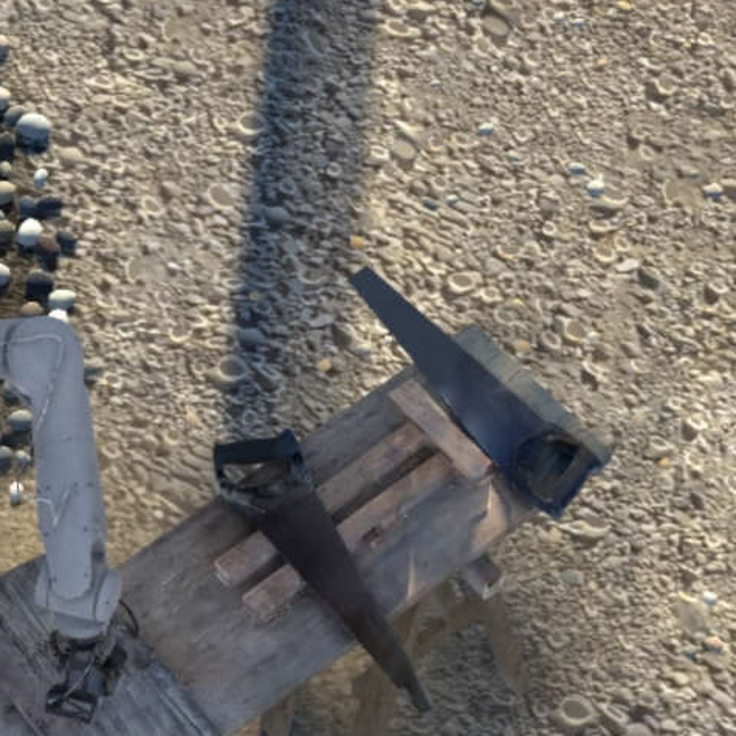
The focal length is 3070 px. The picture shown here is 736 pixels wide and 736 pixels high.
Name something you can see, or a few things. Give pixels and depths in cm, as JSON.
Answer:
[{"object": "black handled handsaw", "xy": [428, 344], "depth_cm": 475.2}, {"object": "wooden plank", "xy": [445, 433], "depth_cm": 463.1}]

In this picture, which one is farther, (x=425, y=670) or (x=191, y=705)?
(x=425, y=670)

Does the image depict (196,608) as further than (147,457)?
No

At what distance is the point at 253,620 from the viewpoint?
176.28 inches

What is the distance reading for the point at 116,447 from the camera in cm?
553.6

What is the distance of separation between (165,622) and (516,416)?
2.077 ft

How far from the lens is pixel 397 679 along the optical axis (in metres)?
4.40

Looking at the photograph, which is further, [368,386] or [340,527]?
[368,386]

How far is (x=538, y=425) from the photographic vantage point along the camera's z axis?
15.293ft

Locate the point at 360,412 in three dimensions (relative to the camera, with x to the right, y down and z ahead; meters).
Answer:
(-0.012, 0.069, 4.681)

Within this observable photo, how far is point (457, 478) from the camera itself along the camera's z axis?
4617mm

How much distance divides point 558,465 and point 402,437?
24.1cm

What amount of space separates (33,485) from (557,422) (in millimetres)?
1207

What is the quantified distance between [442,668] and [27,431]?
883 millimetres

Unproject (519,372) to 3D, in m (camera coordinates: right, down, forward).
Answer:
(0.234, 0.007, 4.727)

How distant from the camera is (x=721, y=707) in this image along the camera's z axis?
526.8 centimetres

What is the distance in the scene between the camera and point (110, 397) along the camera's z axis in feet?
18.35

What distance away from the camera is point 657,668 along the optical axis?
17.415 ft
